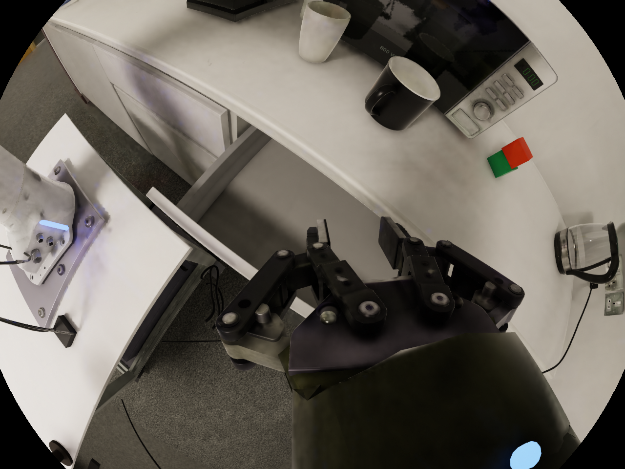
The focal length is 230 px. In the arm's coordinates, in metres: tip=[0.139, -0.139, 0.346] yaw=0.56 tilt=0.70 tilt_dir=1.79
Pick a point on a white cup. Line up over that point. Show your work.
White cup: pixel (320, 28)
Where the gripper would land: (289, 263)
Error right in the picture ≈ 0.003 m
Error up in the picture ≈ 0.313 m
Picture right, in the arm's axes = (cos(yaw), sin(yaw)) = (cos(0.56), sin(0.56)) = (0.847, 0.531)
Picture up, in the arm's axes = (-sin(yaw), cos(yaw)) = (-0.531, 0.847)
Move = error right × picture right + error up × picture up = 0.003 × (0.847, 0.531) + 0.313 × (-0.531, 0.847) = (-0.164, 0.267) m
Goal = tip + move = (0.139, -0.139) + (-0.164, 0.267) = (-0.025, 0.128) m
Distance to move = √((-0.164)² + 0.267²) = 0.313 m
Lined up before the move (within 0.02 m)? 0.313 ≥ 0.02, so no
